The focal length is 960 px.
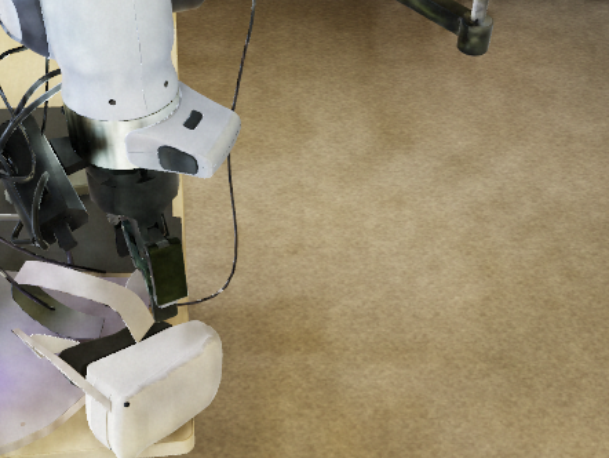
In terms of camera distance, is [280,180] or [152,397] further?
[280,180]

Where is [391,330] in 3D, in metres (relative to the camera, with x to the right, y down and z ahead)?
(0.199, 0.230, 2.184)

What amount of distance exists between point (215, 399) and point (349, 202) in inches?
29.45

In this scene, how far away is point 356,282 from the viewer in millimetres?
2306

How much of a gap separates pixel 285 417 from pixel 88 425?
1.000 m

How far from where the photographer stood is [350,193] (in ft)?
8.457

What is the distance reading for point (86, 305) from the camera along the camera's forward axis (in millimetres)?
1135

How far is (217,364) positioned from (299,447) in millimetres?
967

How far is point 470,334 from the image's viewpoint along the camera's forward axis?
85.84 inches

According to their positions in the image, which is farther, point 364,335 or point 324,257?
point 324,257

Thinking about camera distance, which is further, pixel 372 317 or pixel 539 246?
pixel 539 246

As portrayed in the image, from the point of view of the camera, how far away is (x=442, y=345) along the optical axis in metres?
2.151

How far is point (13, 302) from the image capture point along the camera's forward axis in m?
1.135

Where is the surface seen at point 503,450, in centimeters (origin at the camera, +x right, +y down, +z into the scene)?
(40.2, 44.6, 192.9)

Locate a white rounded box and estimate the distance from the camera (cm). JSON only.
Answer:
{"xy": [175, 364], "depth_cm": 97.0}

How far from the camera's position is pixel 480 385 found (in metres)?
2.062

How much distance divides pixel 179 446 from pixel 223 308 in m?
1.219

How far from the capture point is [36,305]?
107.2 cm
